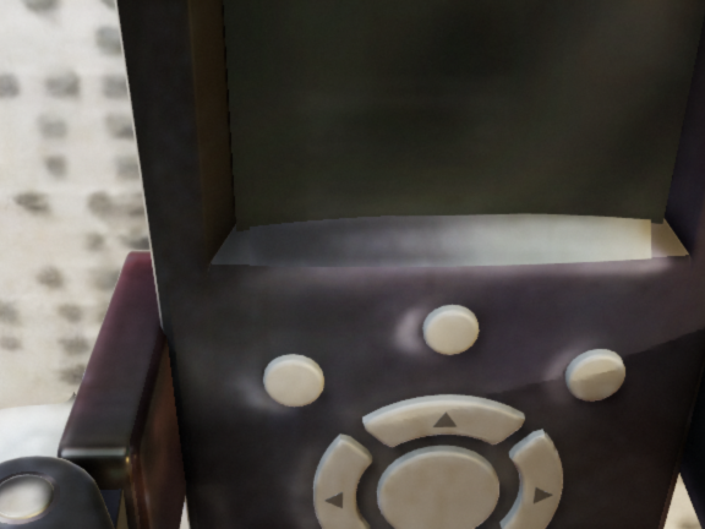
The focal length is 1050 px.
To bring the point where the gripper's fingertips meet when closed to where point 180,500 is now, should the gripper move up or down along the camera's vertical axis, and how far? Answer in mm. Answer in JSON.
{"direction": "down", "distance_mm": 21}

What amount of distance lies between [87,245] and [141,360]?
0.080 meters

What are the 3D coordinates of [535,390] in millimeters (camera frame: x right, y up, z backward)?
(19, -13, -108)

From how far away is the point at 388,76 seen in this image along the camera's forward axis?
0.091 meters

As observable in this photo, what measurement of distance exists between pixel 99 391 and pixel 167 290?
1.2cm

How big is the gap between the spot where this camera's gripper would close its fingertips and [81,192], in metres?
0.070

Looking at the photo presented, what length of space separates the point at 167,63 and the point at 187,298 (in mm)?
24

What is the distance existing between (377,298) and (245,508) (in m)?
0.032

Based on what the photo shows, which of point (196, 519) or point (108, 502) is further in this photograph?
point (196, 519)

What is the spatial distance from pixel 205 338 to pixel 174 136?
22mm

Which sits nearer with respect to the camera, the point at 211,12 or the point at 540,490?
the point at 211,12

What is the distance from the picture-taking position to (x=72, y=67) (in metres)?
0.162

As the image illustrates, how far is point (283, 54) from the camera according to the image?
0.294 feet

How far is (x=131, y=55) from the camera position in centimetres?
8.8

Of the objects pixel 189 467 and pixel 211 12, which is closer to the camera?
pixel 211 12

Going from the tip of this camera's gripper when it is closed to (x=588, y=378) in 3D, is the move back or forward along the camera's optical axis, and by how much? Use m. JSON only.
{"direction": "back", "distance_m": 0.022}

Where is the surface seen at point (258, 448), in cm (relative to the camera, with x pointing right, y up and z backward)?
(-1.0, -1.9, -11.1)

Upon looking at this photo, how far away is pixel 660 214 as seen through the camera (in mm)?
100

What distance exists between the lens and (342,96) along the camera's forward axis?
92mm

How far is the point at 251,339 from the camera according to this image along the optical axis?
0.103 m

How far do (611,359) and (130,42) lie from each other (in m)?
0.055

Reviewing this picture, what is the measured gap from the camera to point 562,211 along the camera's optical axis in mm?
99

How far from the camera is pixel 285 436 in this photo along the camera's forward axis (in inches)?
4.34

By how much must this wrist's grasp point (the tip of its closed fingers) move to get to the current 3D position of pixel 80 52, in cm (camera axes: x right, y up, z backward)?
(-5.1, 3.7, -3.3)

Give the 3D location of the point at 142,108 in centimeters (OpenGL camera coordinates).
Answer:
(-1.8, 1.3, -9.0)
